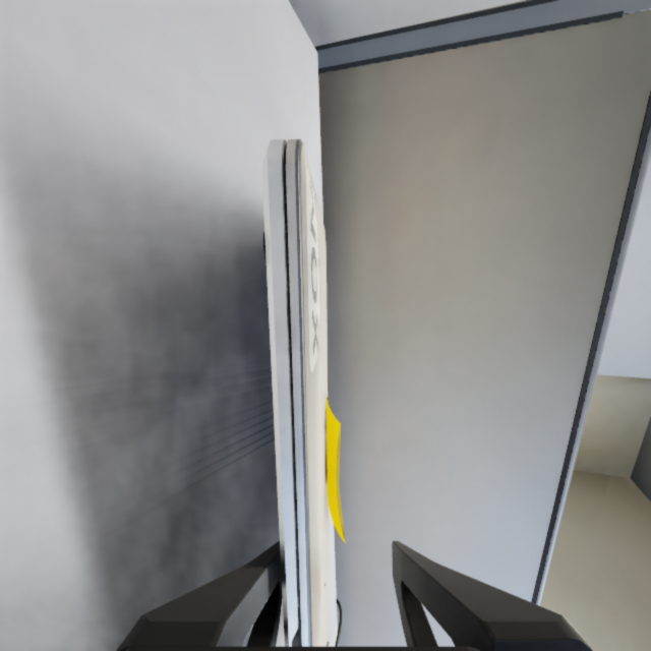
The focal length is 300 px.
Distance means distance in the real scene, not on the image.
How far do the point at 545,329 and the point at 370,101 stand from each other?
0.928ft

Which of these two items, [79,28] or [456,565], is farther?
[456,565]

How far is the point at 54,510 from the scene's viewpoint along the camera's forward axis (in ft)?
0.27

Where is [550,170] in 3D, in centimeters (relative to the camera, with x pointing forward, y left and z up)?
(26.9, -20.0, 13.7)

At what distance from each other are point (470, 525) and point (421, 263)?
34.4 cm

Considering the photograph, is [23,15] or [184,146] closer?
[23,15]

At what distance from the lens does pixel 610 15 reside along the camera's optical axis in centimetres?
23.1

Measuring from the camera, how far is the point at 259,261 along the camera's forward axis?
7.29 inches

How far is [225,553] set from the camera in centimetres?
16.4

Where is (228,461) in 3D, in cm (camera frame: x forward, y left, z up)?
(16.2, 5.2, -7.3)

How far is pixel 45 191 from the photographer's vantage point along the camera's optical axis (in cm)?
7.7

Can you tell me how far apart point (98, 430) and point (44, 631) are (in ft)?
0.17

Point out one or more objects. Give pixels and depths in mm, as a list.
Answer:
- yellow sticky note (334, 444): 181 mm
- closed silver laptop (294, 183): 72 mm

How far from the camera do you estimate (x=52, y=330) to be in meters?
0.08

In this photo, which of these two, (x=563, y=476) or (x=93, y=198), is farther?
(x=563, y=476)

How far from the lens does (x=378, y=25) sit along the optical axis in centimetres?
23.6

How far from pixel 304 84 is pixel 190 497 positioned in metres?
0.29

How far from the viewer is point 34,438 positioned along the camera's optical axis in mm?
77
